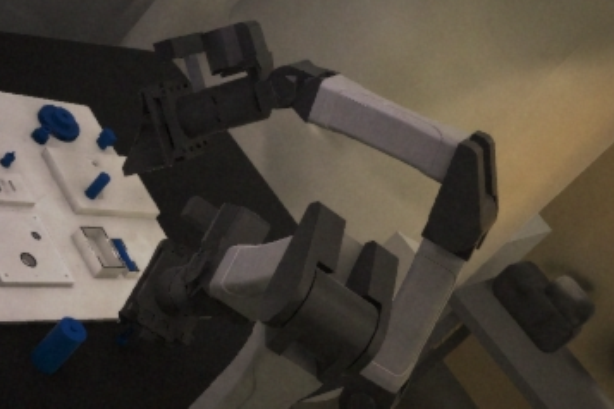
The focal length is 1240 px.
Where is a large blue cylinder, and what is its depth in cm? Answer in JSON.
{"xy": [52, 353], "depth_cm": 132.6}
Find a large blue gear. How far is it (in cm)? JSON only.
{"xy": [57, 117], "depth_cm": 168.1}
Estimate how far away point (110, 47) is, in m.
1.995
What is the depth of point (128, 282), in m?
1.555
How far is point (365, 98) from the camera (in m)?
1.440
